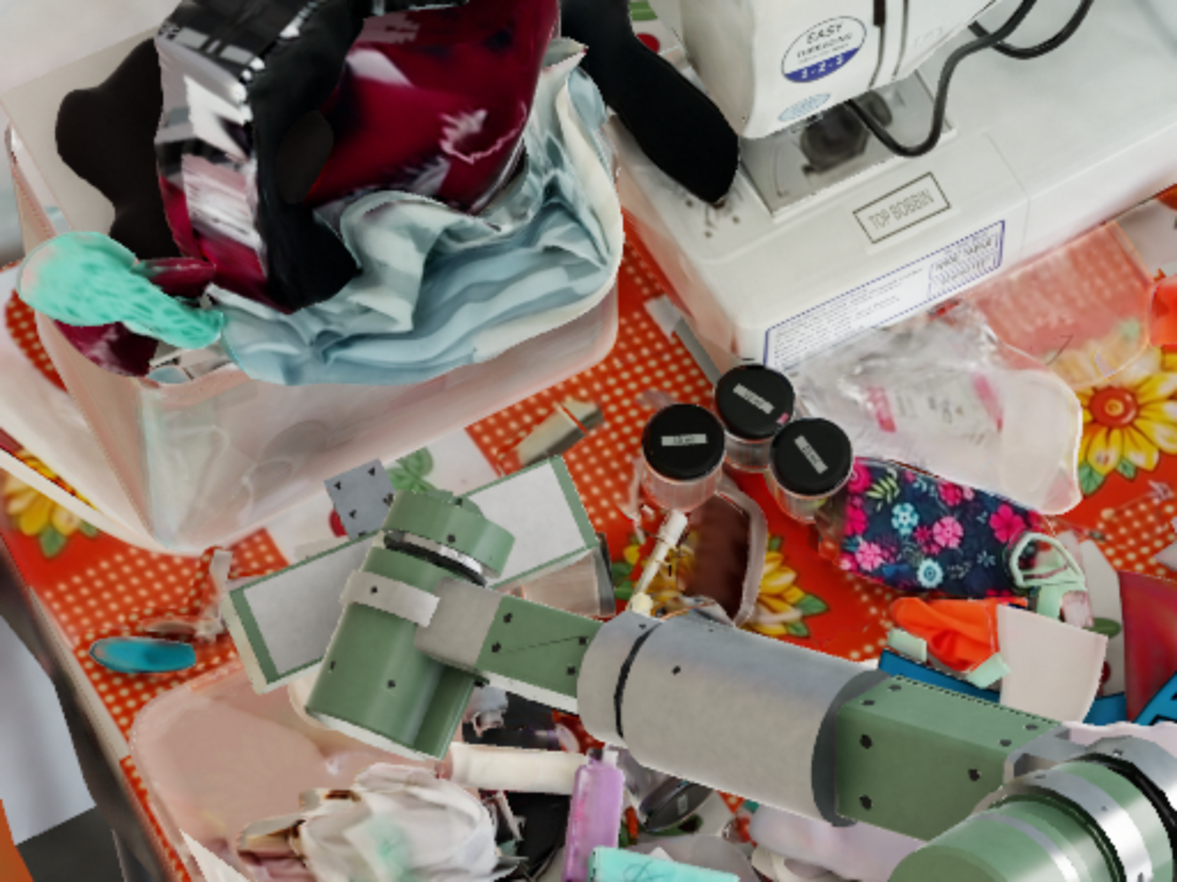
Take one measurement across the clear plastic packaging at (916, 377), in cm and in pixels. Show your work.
Physical size ≈ 13.9 cm
Edges: (818, 346), (1082, 431)
Size in the image = √((1082 − 818)² + (431 − 346)²) = 277 px
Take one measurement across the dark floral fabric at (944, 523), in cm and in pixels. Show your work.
Physical size ≈ 5.8 cm
Edges: (924, 592), (957, 484)
Size in the image = √((957 − 924)² + (592 − 484)²) = 113 px
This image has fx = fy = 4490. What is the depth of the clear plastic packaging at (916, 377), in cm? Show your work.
Depth = focal length × physical size ÷ size in the image = 4490 × 13.9 ÷ 277 = 225.3 cm
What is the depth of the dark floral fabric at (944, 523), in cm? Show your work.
Depth = focal length × physical size ÷ size in the image = 4490 × 5.8 ÷ 113 = 230.5 cm
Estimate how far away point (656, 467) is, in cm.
220.8
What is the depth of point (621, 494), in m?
2.250
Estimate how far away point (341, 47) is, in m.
2.071
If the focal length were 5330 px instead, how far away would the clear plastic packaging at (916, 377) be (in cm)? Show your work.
Depth = focal length × physical size ÷ size in the image = 5330 × 13.9 ÷ 277 = 267.5 cm
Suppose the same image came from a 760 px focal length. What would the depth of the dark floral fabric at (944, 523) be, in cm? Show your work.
Depth = focal length × physical size ÷ size in the image = 760 × 5.8 ÷ 113 = 39.0 cm
